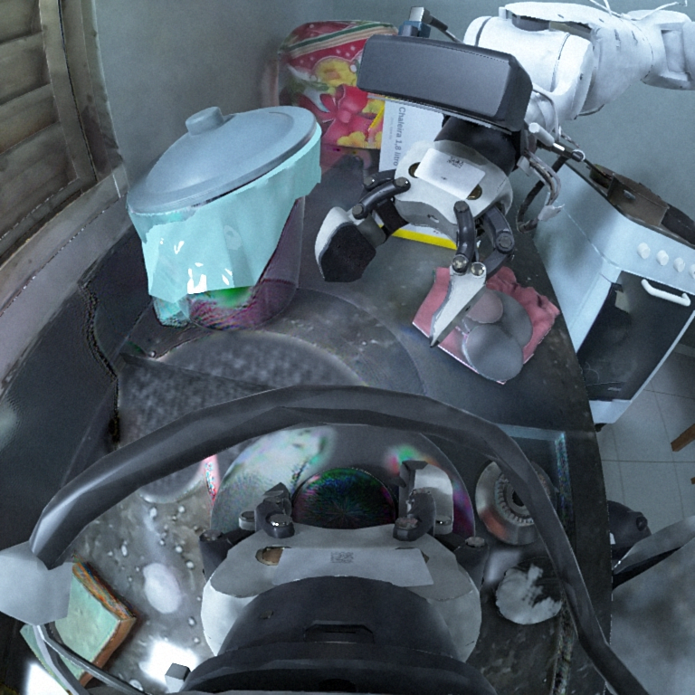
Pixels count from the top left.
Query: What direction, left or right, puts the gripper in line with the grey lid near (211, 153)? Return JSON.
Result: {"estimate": "left"}
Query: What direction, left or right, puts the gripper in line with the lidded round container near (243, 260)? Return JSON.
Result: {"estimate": "left"}
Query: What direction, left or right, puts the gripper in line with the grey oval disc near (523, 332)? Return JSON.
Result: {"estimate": "right"}
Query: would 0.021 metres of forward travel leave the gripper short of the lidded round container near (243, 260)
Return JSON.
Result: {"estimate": true}
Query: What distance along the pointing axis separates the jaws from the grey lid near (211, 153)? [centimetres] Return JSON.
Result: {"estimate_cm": 1.5}
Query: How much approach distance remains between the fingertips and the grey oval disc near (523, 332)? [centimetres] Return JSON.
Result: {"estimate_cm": 15.6}
